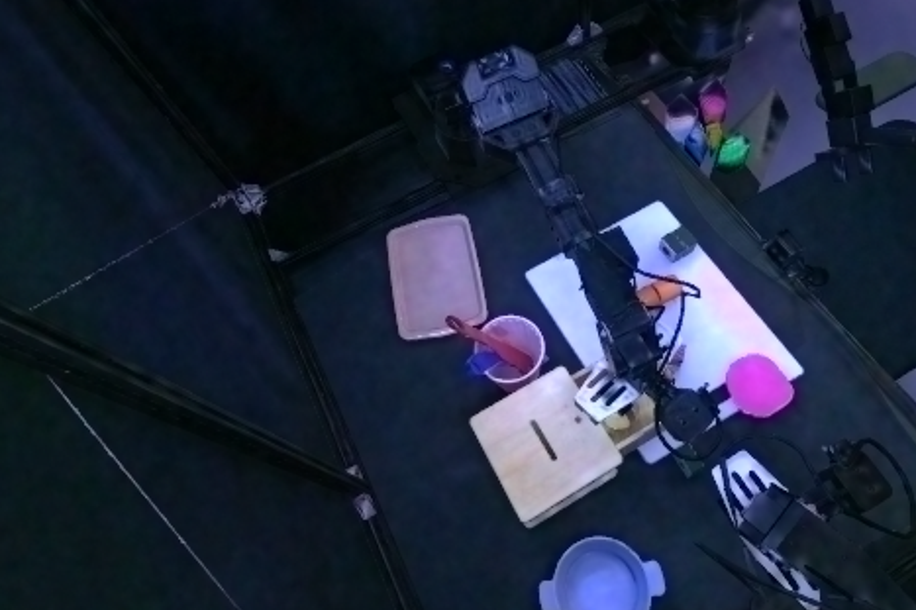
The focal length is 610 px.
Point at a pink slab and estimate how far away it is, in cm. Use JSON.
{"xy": [758, 393], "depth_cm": 90.0}
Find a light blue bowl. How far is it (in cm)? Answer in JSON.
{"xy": [605, 593], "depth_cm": 81.1}
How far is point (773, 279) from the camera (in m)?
0.989
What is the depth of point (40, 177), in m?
0.486
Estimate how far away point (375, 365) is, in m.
0.997
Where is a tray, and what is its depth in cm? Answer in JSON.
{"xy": [442, 275], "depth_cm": 105.5}
